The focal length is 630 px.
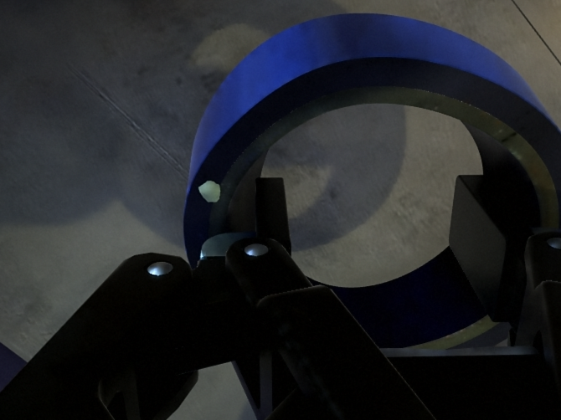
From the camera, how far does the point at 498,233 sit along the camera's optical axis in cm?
13.7

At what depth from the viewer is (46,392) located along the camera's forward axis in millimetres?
86

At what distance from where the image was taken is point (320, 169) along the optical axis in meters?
0.223

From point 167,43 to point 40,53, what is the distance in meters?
0.042

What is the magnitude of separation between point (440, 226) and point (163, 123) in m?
0.106

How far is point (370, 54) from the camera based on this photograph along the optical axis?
0.126 m

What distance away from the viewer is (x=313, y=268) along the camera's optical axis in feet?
0.783

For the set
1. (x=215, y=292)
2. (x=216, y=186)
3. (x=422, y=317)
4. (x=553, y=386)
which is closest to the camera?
(x=553, y=386)

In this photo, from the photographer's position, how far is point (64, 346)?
95 millimetres

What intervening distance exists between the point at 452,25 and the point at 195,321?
138 mm

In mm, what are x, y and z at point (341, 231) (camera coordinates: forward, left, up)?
(233, -22, -8)

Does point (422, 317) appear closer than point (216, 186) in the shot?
No

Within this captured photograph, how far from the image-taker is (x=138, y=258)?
0.392 ft

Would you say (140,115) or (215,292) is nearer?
(215,292)

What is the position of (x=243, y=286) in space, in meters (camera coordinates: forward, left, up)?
(0.112, 0.007, -0.014)

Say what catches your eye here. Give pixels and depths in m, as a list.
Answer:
- blue tape roll (307, 89): 0.130 m

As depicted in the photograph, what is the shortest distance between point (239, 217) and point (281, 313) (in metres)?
0.071

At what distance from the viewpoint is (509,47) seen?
0.207m
